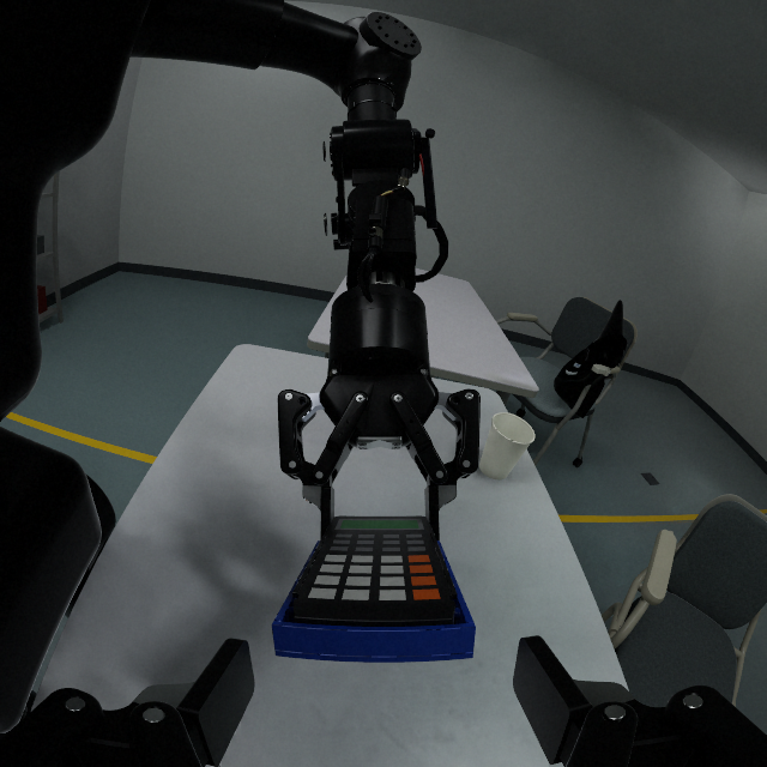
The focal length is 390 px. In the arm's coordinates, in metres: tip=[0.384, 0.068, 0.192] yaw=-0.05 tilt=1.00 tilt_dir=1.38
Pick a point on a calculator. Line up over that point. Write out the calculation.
Calculator: at (375, 560)
Where the gripper would land: (319, 741)
Gap right in the image ≈ 0.002 m
Gap up in the image ≈ 0.059 m
Image right, in the arm's axes = (cos(yaw), sin(yaw)) = (cos(-0.05), sin(-0.05)) = (0.999, -0.050)
Image up, in the arm's axes = (-sin(yaw), cos(yaw)) = (0.050, 0.999)
Move = gap right × image right + gap up × image up = 0.002 × (0.999, -0.050) + 0.059 × (0.050, 0.999) = (0.005, 0.059) m
New position = tip + move = (0.384, 0.068) + (0.005, 0.059) = (0.389, 0.127) m
Distance to move = √(0.005² + 0.059²) = 0.059 m
Lined up already (within 0.02 m)? 0.059 ≥ 0.02, so no
